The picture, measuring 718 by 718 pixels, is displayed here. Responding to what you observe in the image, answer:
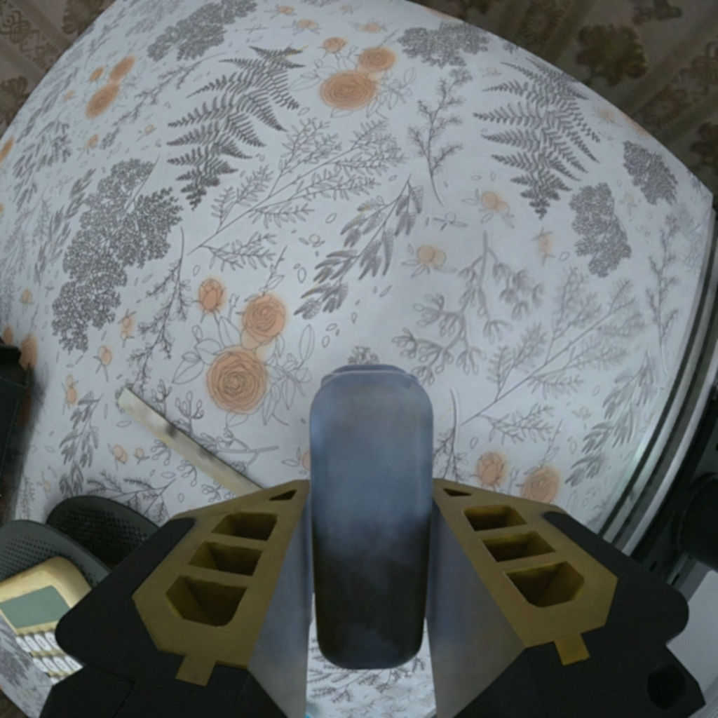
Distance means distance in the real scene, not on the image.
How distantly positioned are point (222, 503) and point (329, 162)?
214 mm

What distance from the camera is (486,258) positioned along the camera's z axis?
0.688 ft

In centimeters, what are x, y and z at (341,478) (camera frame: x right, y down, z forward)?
(-0.3, 2.3, 6.8)

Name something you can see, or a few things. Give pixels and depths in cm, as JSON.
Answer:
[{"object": "beige wooden stick", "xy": [170, 437], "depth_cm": 21.1}, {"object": "blue rounded block", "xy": [386, 564], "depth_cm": 6.7}]

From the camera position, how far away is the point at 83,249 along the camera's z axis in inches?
8.70

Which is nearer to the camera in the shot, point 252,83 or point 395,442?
point 395,442

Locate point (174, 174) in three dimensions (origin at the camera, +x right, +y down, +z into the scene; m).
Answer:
(-0.132, -0.132, 0.219)

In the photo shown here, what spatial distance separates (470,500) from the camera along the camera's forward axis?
0.236 ft

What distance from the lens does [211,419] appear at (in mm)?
214

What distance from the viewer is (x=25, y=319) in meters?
0.222

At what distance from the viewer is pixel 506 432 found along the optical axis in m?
0.207

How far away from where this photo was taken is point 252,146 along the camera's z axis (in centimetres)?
21.7

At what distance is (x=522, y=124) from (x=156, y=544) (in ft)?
0.977

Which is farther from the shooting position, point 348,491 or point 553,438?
point 553,438

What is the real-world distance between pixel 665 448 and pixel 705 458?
4.0 centimetres

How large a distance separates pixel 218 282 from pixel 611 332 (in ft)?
0.840

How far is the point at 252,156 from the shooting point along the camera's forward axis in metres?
0.217

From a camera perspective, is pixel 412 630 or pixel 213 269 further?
pixel 213 269
